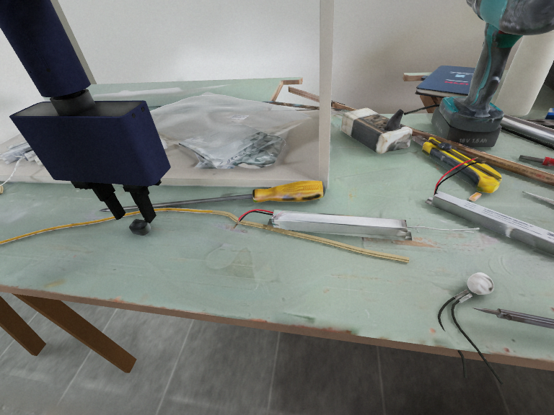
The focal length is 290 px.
Q1. In this picture, how far from the camera is the spot at (229, 161), in cm? Round it. Answer in JSON.
A1. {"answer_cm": 51}

Q2. Going by depth from the camera, is the clear plastic bag @ (268, 147) the nearer one relative to the long silver power supply @ (449, 205)? Answer in JSON.
A2. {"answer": false}

Q3. Depth estimate for the yellow screwdriver @ (293, 192), please. Measure in cm. Round it. Answer in JSON.
A3. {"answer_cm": 43}

Q4. Compare the spot at (39, 152) with the small rounded block @ (138, 228): which one is closer to the camera? Answer in JSON.
A4. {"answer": "spot at (39, 152)"}

